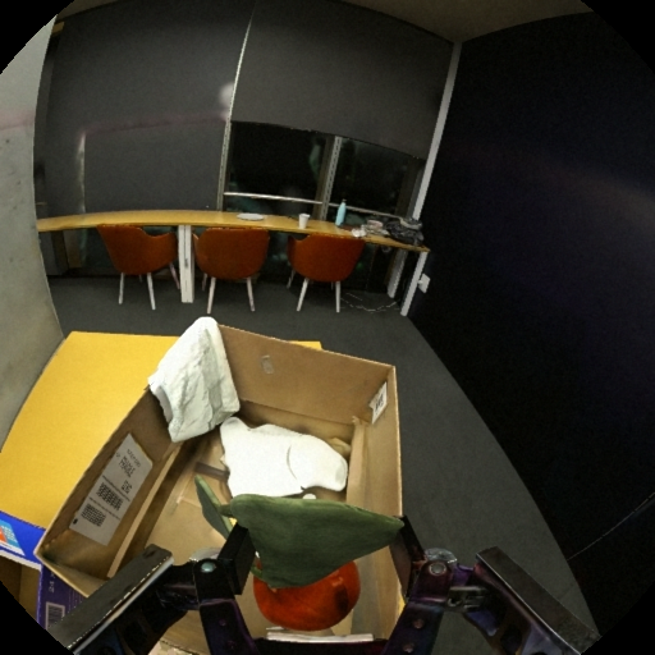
Check whether the distance from the camera to the spot at pixel (229, 450) is below 110 centimetres. Yes or no? -> Yes
Along the viewing direction, how far away is the chair @ (221, 230)? No need to be exact. -> 181 centimetres
Give the range difference of the spot at pixel (282, 397) relative to the white cloth @ (192, 379). No need to be exact. -> 15 centimetres
Tell me the distance from the viewpoint to the spot at pixel (220, 360). No need to be exact. -> 49 centimetres
The white cloth @ (192, 379) and the chair @ (221, 230): distance? No need to be exact. -> 167 centimetres
Tell me the distance between the camera and the spot at pixel (495, 526). No need to be exact. -> 109 centimetres
Give the depth of the spot at pixel (184, 435) relative to the camera. No need to be exact. -> 40 centimetres
What's the distance from my viewpoint to the spot at pixel (337, 476)? No need to be exact. -> 53 centimetres
